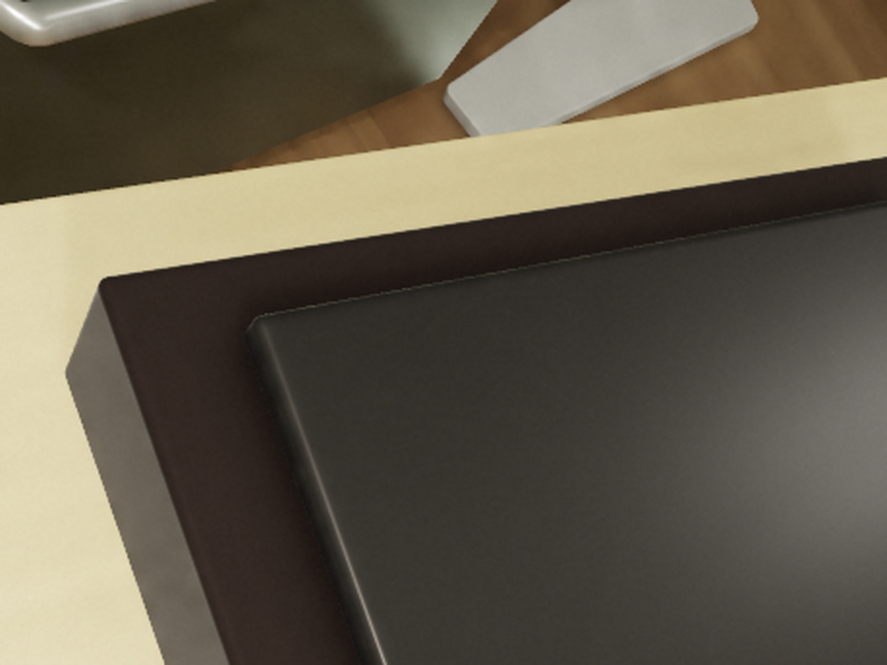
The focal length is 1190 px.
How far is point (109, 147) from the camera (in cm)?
120.4
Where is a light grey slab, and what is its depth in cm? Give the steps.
Pixel: (486, 113)
Endpoints: (570, 0), (630, 88)
Size in pixels = √((630 − 570)² + (88 − 0)²) = 107 px
Real size ≈ 16.4 cm
Distance from the camera = focal length × real size / size in pixels = 1190 × 16.4 / 107 = 182.4 cm
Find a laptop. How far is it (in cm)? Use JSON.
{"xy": [787, 584], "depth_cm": 48.9}
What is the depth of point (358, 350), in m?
0.423
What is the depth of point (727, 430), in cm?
49.5
